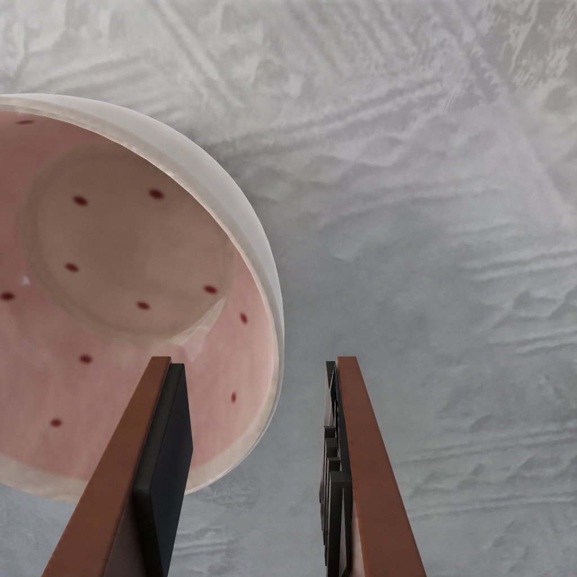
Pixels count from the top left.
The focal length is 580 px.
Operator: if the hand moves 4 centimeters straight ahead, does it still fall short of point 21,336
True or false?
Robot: true
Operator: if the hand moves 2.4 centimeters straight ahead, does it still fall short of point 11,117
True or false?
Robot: true
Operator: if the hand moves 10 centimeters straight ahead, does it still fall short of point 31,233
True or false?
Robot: false
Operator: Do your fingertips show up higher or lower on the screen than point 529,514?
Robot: In the picture, the fingertips appear higher than point 529,514.
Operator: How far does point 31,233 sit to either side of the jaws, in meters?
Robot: 0.080 meters left or so.
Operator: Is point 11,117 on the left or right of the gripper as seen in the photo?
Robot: Left for point 11,117.
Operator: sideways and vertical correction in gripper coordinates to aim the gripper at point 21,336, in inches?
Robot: Go 3.4 inches left and 1.0 inches down.
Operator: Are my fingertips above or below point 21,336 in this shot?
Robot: In the shot, the fingertips are below point 21,336.
